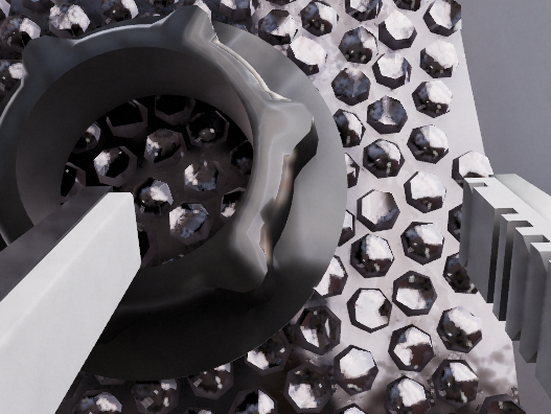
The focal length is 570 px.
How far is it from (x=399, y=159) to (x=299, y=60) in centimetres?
3.5

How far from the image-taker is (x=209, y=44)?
0.117m

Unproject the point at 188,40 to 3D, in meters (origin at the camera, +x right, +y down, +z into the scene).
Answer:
(-0.018, -0.034, 0.117)

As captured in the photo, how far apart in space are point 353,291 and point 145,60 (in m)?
0.068

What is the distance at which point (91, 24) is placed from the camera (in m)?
0.148

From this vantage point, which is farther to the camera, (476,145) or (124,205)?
(476,145)

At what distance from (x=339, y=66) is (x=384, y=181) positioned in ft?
0.108

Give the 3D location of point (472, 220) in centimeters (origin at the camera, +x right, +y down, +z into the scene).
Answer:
(2.5, 0.2, 7.2)

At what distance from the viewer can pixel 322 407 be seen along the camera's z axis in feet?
0.394

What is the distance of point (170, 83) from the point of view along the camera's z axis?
13.2 cm

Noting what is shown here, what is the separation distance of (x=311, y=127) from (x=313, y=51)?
3.7cm

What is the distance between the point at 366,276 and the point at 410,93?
4.9 centimetres

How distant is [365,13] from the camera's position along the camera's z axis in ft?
0.482

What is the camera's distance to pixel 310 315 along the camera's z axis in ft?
0.400

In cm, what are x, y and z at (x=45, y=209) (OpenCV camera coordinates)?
(-4.8, 0.1, 12.1)

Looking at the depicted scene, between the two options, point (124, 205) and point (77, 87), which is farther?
point (77, 87)

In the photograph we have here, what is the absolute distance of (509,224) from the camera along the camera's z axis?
6.0 cm

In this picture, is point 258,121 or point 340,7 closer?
point 258,121

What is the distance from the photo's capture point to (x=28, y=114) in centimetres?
11.4

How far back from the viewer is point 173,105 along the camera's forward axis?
5.45 inches

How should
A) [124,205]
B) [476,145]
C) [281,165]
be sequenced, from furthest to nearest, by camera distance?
[476,145] → [281,165] → [124,205]

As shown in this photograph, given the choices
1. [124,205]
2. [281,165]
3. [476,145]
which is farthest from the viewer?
[476,145]

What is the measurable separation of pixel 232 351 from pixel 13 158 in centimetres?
5.8
